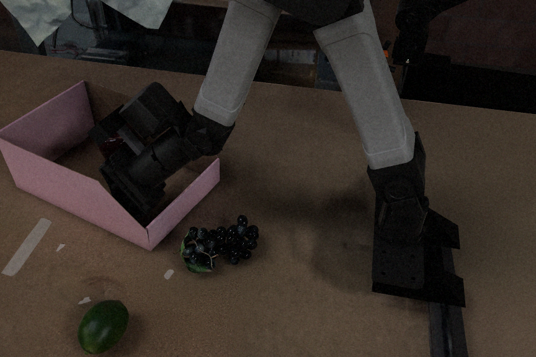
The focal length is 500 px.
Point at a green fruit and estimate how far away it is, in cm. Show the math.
Position in the image: (96, 327)
Endpoints: (77, 339), (128, 313)
Size in the image = sqrt((128 - 77)^2 + (339 - 313)^2) = 57 px
Physical size ≈ 7.2 cm
Distance = focal length * physical size / size in the image = 500 * 7.2 / 57 = 63.2 cm
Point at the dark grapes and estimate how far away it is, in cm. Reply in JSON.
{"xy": [201, 238], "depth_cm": 75.6}
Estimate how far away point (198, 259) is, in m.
0.76
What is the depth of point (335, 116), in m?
1.10
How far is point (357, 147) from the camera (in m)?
1.02
